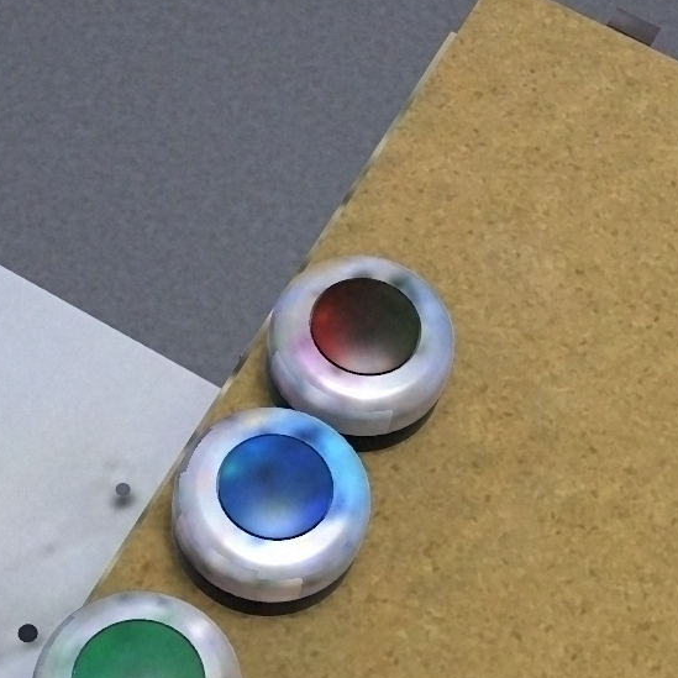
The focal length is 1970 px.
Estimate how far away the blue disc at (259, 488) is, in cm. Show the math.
Real size ≈ 4.0 cm
Opposite edges: (218, 488), (330, 488)
Size in the image = 330 − 218 = 112 px
Depth = focal length × real size / size in the image = 1970 × 4.0 / 112 = 70.4 cm
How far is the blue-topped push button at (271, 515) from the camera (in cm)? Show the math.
Real size ≈ 7.6 cm
Opposite edges: (271, 407), (271, 616)
Size in the image = 616 − 407 = 209 px
Depth = focal length × real size / size in the image = 1970 × 7.6 / 209 = 71.6 cm
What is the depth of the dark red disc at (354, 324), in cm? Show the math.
Real size ≈ 4.1 cm
Opposite edges: (312, 314), (417, 340)
Size in the image = √((417 − 312)² + (340 − 314)²) = 108 px
Depth = focal length × real size / size in the image = 1970 × 4.1 / 108 = 74.8 cm
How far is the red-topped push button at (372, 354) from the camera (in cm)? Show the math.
Real size ≈ 7.1 cm
Opposite edges: (277, 301), (440, 393)
Size in the image = √((440 − 277)² + (393 − 301)²) = 187 px
Depth = focal length × real size / size in the image = 1970 × 7.1 / 187 = 74.8 cm
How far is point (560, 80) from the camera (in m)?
0.867
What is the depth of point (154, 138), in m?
2.302
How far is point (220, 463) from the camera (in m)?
0.706
